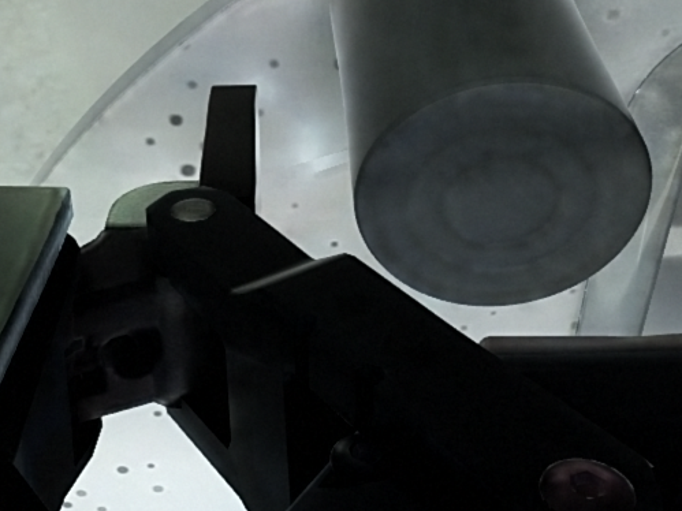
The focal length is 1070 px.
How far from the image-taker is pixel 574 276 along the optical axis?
0.167 m

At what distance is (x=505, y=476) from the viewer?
0.254ft

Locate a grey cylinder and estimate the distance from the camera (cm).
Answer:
(447, 56), 14.9 cm

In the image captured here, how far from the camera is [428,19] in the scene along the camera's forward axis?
158 millimetres

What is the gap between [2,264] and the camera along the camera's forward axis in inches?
4.01

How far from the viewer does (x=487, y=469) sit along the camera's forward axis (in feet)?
0.256

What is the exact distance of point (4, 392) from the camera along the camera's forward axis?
0.316 feet

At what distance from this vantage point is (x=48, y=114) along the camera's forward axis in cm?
87.3

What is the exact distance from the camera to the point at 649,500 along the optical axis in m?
0.076
